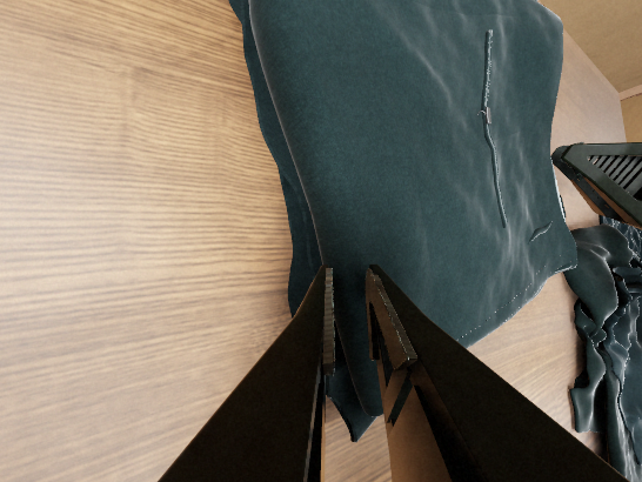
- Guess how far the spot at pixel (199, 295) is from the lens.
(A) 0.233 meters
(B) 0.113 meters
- (B)
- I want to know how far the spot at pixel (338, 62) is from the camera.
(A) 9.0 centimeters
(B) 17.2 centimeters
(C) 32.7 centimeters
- (A)
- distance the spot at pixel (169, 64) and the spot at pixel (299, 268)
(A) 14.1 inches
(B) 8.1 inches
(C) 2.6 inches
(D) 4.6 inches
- (D)
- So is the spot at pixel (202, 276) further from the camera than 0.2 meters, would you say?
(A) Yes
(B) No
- (B)
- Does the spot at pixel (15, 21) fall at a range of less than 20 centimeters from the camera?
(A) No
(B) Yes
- (B)
